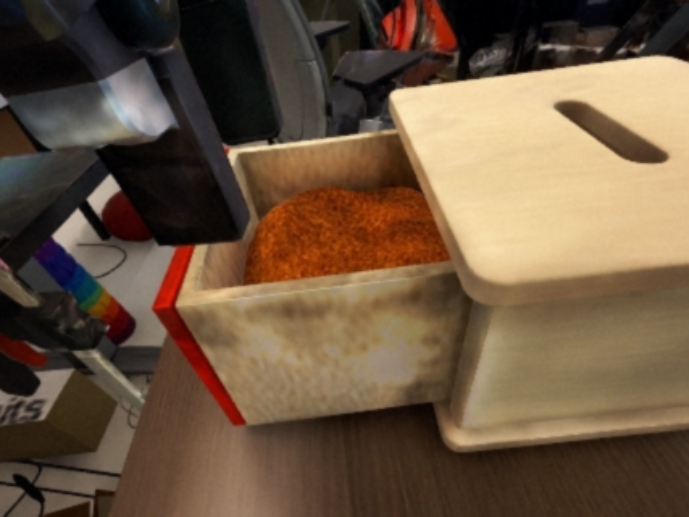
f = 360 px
Is it the case that point column 418, row 307 lies farther from the camera than point column 400, row 378? Return a boolean.
False

Give the depth of point column 538, row 128 relative to the camera. Report lengths in cm. No need to be exact. Digits only.
14

Measure the straight-line distance from point column 538, row 128 to point column 400, row 378. Report lengths in cm. No need to be exact. Digits only.
12

